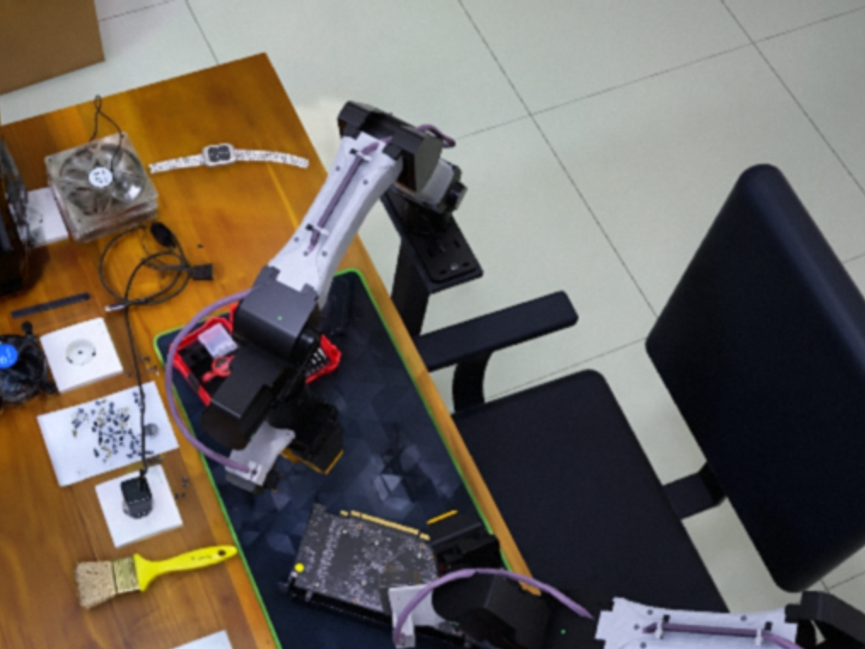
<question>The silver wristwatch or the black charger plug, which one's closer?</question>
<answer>the black charger plug</answer>
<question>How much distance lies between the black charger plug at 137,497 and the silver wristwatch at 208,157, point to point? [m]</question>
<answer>0.54 m</answer>
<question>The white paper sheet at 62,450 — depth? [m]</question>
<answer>1.49 m</answer>
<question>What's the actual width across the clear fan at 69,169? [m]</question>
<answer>0.13 m</answer>
